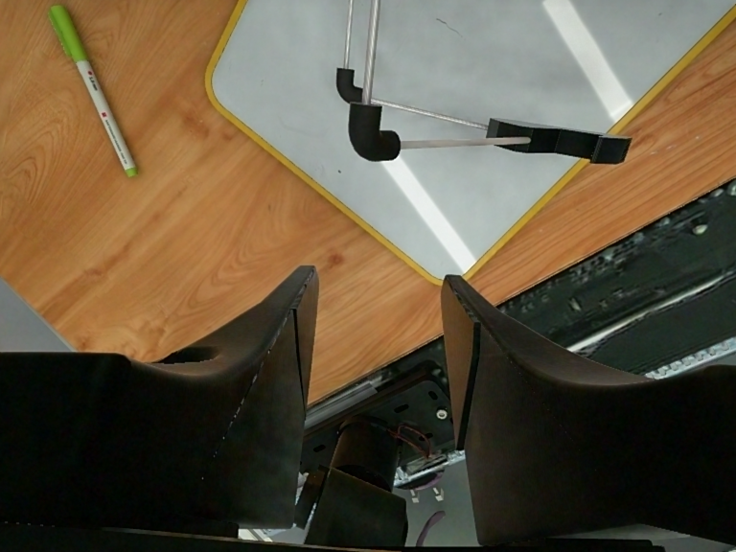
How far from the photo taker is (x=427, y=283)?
1.268 ft

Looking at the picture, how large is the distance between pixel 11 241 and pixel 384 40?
456 mm

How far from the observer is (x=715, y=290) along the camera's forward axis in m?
0.336

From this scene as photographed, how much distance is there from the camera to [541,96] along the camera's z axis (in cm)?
30.6

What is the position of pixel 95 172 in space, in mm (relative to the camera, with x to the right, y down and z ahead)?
(-265, -101, 412)

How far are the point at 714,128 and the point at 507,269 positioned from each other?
0.561ft

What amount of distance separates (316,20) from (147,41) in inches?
5.91

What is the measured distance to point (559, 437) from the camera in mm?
62

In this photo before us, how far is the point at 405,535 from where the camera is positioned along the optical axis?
1.063ft

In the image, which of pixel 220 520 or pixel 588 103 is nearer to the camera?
pixel 220 520

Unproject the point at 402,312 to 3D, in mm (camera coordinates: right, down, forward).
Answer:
(33, 35, 404)

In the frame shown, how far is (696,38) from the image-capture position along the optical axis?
0.276 m

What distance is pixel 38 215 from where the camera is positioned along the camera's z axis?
0.447 meters

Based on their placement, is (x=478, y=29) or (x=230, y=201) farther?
(x=230, y=201)

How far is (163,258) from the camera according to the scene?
1.429 feet

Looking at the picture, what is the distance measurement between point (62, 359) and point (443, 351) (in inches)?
15.39

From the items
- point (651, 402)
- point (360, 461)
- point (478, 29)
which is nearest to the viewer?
point (651, 402)
